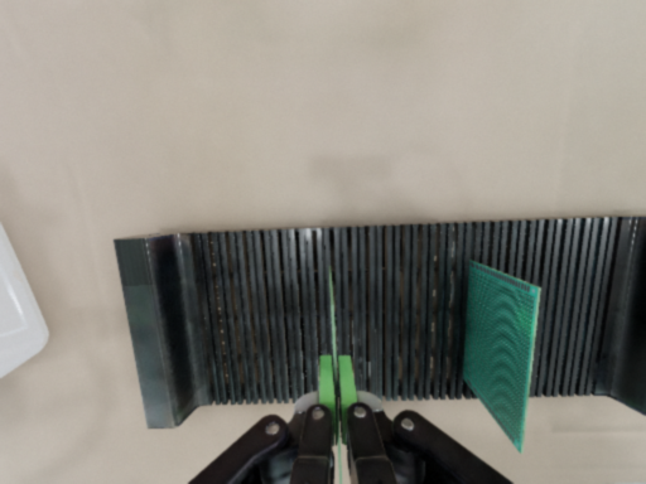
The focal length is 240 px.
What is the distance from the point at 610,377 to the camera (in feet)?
0.761

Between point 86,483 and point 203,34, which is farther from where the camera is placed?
point 86,483

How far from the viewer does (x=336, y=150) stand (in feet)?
0.749

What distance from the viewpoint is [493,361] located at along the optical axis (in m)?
0.189

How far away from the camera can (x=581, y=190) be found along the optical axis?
0.760 feet

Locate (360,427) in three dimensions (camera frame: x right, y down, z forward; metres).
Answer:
(0.015, 0.074, 0.094)

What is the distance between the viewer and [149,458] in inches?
11.29

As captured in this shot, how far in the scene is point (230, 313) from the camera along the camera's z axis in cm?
22.7

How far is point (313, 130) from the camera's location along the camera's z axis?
0.740 ft

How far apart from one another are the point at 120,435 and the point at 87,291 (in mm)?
178

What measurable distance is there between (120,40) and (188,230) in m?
0.177

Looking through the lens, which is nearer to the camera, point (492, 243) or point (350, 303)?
point (492, 243)

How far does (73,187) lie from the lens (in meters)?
0.236

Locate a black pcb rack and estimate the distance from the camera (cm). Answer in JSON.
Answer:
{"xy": [608, 284], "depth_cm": 22.1}

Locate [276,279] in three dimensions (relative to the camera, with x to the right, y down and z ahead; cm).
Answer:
(-4.3, 3.4, 22.1)

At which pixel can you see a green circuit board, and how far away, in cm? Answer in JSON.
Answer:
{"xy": [492, 303], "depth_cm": 18.8}

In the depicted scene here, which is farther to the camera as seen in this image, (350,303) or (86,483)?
(86,483)

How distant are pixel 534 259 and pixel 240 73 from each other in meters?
0.316

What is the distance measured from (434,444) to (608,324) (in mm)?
267
